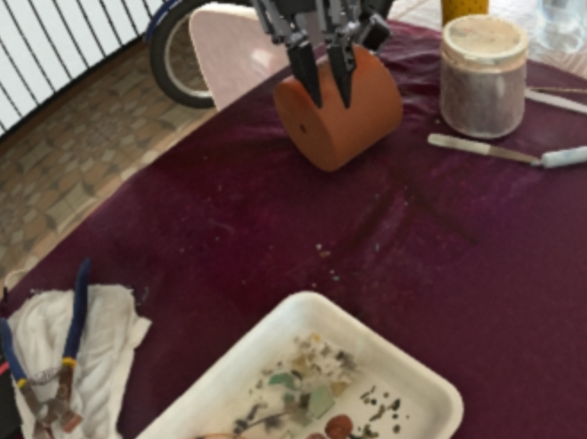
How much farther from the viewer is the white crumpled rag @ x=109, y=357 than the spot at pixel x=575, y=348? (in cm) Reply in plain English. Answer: How much farther the white crumpled rag @ x=109, y=357 is than the spot at pixel x=575, y=348 from the camera: 10.8 cm.
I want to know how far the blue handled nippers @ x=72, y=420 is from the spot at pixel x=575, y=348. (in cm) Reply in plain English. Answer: The distance separating the blue handled nippers @ x=72, y=420 and the spot at pixel x=575, y=348 is roughly 45.5 cm.
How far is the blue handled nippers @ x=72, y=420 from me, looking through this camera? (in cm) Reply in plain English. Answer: The distance between the lens and the blue handled nippers @ x=72, y=420 is 35.6 cm.
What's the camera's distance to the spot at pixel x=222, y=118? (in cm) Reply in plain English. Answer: The distance from the camera to the spot at pixel x=222, y=118 comes out to 64.1 cm.
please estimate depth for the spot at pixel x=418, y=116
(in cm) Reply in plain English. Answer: The camera sees the spot at pixel x=418, y=116 at a depth of 53.6 cm.
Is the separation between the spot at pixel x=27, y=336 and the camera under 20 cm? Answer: no
